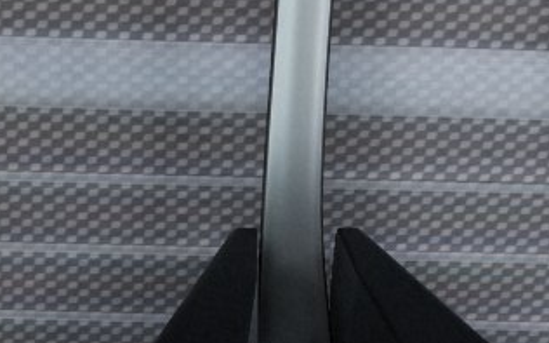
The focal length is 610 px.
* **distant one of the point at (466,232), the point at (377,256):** The point at (466,232).
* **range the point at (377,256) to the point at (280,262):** 1.4 centimetres.
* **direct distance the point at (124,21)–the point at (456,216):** 6.7 centimetres.
